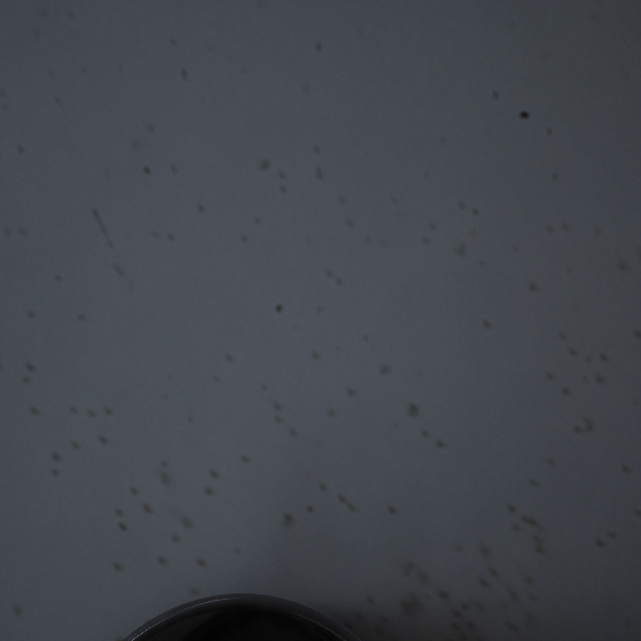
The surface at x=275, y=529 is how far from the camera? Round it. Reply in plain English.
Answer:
Close to 20 centimetres.
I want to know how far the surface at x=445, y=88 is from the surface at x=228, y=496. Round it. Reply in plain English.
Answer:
The distance is about 19 centimetres.
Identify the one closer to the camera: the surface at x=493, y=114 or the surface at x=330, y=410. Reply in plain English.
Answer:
The surface at x=330, y=410 is nearer.
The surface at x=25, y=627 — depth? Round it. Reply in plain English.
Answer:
About 18 centimetres.
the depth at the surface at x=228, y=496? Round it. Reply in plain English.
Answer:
20 centimetres from the camera.
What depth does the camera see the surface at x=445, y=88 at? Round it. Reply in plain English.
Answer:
It's roughly 27 centimetres from the lens.
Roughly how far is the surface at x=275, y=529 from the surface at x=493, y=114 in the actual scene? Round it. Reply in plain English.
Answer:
I'd say 19 centimetres.
